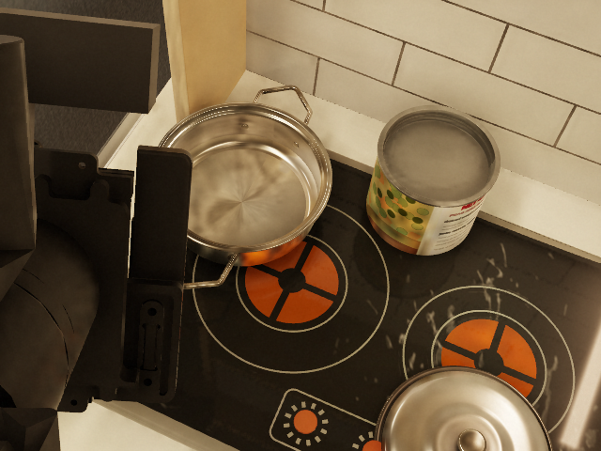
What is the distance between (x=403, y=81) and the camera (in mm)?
478

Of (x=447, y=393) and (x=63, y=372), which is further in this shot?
(x=447, y=393)

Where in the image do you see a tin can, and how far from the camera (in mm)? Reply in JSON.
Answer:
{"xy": [423, 200], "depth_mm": 416}

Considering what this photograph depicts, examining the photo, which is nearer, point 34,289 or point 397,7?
point 34,289

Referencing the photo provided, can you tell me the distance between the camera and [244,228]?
0.464 metres

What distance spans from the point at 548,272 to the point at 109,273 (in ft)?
0.889

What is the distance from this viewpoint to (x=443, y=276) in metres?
0.457

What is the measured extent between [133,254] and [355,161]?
211 millimetres

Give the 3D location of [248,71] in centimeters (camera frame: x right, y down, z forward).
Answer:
(-3.4, -10.0, 53.0)

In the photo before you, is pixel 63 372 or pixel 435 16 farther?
pixel 435 16

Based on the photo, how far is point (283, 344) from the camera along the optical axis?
1.411 feet

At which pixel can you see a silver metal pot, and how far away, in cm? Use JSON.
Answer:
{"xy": [250, 147], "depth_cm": 49.2}

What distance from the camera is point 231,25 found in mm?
471

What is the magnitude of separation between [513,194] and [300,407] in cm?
18.8

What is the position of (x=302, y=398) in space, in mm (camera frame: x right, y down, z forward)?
(1, 88, 416)

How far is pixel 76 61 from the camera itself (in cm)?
23.8

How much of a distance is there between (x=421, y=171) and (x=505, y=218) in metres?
0.078

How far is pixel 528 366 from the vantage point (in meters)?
0.432

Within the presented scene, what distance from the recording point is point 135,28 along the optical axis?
0.236 m
